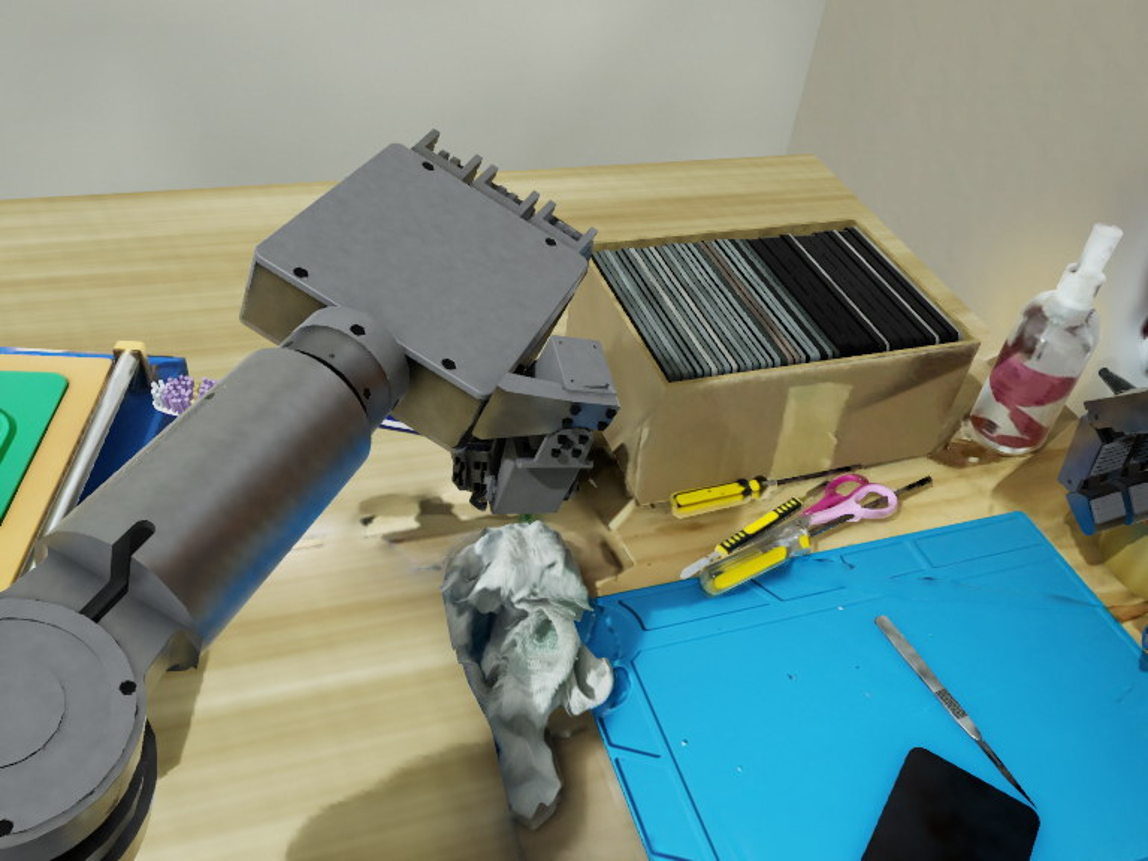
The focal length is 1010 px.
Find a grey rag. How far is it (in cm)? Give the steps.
Location: (525, 585)
Opposite edges: (469, 686), (585, 645)
Size in the image = √((585 − 469)² + (686 − 645)²) = 123 px
Physical size ≈ 6.6 cm
Depth = focal length × physical size / size in the image = 1010 × 6.6 / 123 = 54.2 cm
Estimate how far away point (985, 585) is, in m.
0.66
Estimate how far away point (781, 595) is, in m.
0.63
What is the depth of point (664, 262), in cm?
72.8
